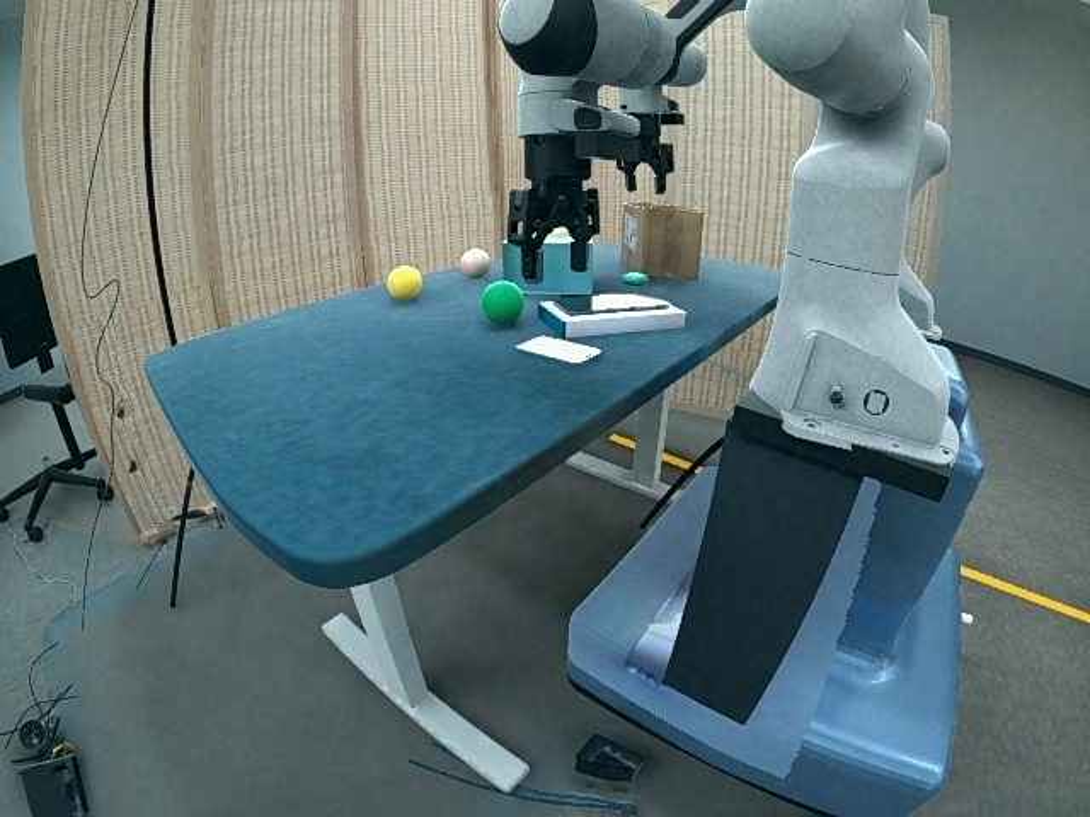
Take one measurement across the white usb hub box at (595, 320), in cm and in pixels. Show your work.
True span: about 21.3 cm
Edge pixels: (540, 319), (684, 323)
Apparent span = sqrt((684 - 540)^2 + (323 - 319)^2) = 144 px
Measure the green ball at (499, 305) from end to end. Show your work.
True span: about 6.0 cm
Edge pixels: (487, 318), (517, 287)
Apparent span = sqrt((517 - 487)^2 + (318 - 287)^2) = 43 px
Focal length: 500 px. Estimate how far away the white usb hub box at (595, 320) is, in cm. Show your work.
Distance = focal length * true span / apparent span = 500 * 21.3 / 144 = 74.0 cm
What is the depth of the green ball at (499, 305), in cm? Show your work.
Distance = focal length * true span / apparent span = 500 * 6.0 / 43 = 69.8 cm
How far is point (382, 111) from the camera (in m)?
1.317
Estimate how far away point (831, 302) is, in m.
0.356
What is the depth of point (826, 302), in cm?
35.9
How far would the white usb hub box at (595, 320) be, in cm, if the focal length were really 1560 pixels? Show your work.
Distance = focal length * true span / apparent span = 1560 * 21.3 / 144 = 230.8 cm
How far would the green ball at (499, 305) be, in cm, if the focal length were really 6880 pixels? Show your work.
Distance = focal length * true span / apparent span = 6880 * 6.0 / 43 = 960.0 cm
